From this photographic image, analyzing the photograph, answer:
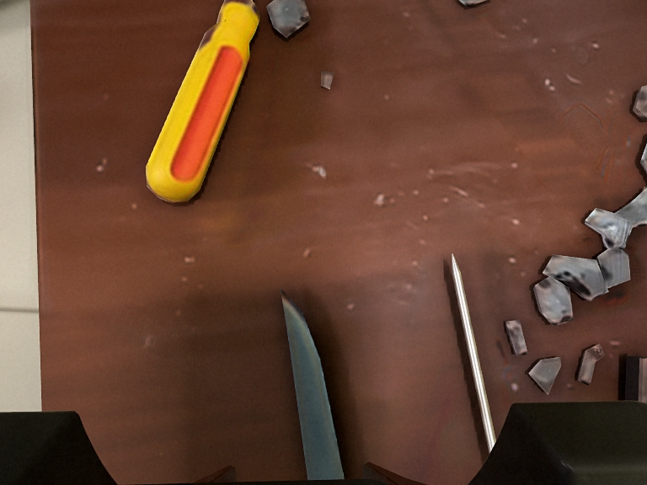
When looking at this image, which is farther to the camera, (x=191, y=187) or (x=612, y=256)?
(x=612, y=256)

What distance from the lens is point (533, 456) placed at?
0.154ft

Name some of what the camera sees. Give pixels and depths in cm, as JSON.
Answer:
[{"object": "blue handled thin screwdriver", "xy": [481, 402], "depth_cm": 19.4}, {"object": "yellow orange handled screwdriver", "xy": [197, 144], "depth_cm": 19.6}, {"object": "wooden handled kitchen knife", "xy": [316, 458], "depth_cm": 18.9}]

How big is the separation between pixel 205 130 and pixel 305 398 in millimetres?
151

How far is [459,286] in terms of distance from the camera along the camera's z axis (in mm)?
204

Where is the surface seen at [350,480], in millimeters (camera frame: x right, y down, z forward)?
(3, 24, 38)

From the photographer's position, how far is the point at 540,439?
4.6cm

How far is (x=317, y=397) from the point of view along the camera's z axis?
0.195 metres

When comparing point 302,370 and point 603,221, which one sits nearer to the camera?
point 302,370

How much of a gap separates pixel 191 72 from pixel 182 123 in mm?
32

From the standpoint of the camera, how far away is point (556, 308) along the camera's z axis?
210 mm

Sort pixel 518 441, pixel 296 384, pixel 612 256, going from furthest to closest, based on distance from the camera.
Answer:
pixel 612 256
pixel 296 384
pixel 518 441

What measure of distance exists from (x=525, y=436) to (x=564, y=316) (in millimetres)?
193

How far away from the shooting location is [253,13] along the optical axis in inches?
8.72

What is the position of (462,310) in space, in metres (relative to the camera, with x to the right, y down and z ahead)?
(0.073, 0.036, 0.203)

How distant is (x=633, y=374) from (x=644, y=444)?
21.0 centimetres

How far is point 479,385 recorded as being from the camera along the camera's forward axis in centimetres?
19.5

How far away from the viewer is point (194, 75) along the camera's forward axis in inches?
7.94
